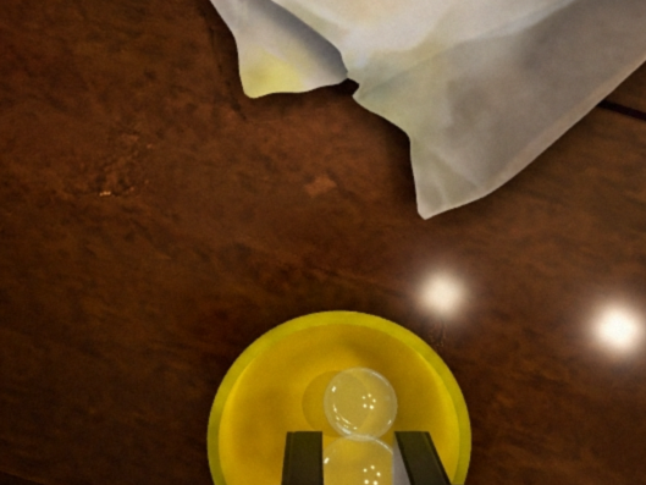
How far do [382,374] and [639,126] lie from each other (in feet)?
0.31

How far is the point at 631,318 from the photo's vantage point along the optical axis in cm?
22.2

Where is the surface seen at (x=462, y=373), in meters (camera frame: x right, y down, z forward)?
(0.037, 0.035, 0.222)

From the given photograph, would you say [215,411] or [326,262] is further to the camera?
[326,262]

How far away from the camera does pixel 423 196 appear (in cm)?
20.6

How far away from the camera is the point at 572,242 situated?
0.22 metres

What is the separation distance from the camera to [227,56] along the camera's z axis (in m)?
0.21

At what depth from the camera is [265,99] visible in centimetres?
21.6

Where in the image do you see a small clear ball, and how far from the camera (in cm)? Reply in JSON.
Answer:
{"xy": [344, 404], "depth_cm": 21.2}

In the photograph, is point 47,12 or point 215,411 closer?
point 215,411

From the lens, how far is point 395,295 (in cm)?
22.1

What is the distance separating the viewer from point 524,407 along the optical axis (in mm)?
223

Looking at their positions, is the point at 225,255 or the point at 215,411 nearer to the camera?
the point at 215,411

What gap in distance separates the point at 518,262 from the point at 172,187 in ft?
0.31

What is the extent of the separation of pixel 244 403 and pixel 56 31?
108mm

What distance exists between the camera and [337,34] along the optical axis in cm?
18.2

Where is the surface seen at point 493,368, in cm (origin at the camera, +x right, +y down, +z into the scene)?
(4.6, 3.4, 22.2)

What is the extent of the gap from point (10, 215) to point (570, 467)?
164 millimetres
